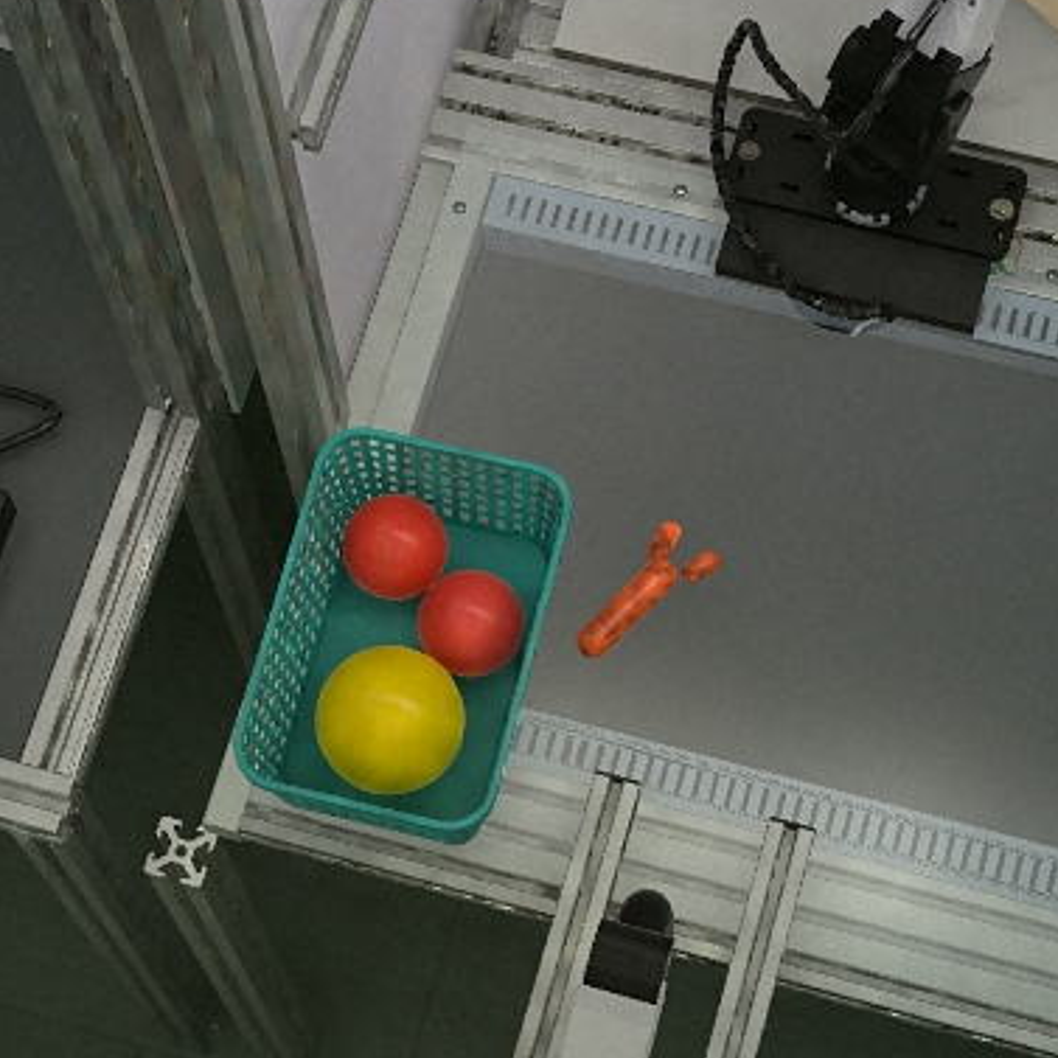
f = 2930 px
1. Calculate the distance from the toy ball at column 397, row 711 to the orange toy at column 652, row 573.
approximately 0.21 m
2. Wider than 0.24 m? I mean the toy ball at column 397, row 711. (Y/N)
N
